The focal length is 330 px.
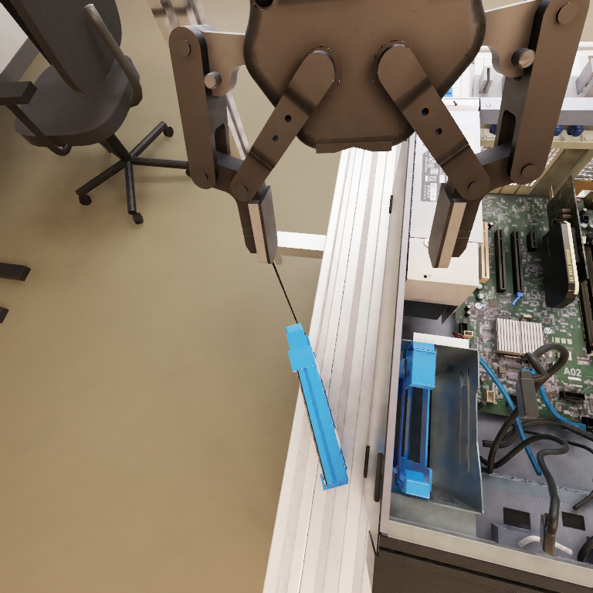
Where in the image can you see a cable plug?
(546, 541)

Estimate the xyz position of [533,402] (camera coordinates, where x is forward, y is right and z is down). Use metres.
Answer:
(0.195, 0.141, 0.063)

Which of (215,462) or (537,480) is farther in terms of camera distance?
(215,462)

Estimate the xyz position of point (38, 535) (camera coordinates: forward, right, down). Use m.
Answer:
(1.162, -0.919, 0.853)

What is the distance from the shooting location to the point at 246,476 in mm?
1146

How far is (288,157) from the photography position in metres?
1.689

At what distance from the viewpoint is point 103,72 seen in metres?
1.193

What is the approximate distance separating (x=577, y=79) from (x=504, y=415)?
0.595 metres

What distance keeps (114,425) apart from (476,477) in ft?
4.549

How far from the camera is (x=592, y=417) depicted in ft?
1.184

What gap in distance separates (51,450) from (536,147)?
5.540ft

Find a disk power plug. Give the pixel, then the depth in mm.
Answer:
(523, 391), 199 mm

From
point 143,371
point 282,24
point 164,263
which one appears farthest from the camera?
point 164,263

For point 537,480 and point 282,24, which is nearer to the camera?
point 282,24

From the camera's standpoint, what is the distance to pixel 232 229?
156.0cm

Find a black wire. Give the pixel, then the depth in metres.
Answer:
[532,359], 0.203 metres

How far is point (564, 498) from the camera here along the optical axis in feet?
0.893

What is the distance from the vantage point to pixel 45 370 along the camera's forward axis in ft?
4.618

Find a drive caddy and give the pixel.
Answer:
(297, 357)

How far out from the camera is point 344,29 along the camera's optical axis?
0.110 m

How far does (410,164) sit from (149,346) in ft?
4.363
